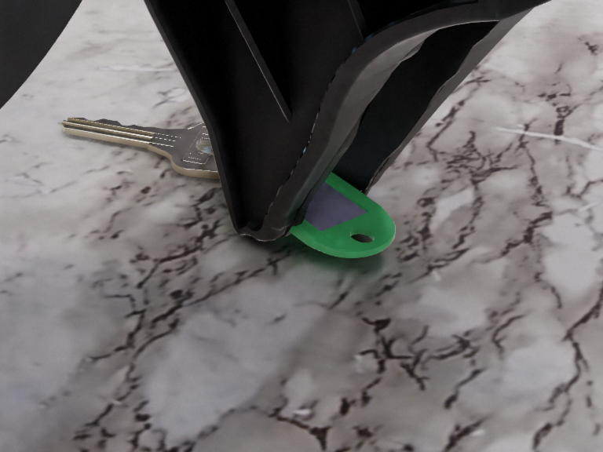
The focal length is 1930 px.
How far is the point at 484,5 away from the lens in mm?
338

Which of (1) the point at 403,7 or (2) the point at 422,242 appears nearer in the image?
(1) the point at 403,7

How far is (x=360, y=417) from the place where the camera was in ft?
1.272

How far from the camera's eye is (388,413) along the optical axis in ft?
1.277

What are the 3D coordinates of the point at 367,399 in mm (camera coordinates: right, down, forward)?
(13, 35, 393)

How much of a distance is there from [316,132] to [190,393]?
2.37 inches

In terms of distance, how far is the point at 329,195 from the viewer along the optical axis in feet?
1.463

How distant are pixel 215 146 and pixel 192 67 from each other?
2.1 centimetres

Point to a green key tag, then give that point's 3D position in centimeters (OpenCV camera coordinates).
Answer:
[349,211], at (1.1, -0.3, 44.1)

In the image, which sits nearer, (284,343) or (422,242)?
(284,343)

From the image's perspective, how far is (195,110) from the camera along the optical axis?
49.4 centimetres

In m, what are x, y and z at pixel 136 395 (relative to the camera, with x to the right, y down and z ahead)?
(-0.033, 0.034, 0.389)

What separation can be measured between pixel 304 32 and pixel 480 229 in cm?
7.8

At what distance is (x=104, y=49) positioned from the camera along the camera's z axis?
520mm

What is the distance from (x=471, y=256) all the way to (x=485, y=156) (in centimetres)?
4.8

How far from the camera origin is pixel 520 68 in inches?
20.77

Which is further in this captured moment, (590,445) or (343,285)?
(343,285)

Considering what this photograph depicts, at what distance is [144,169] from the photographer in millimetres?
466
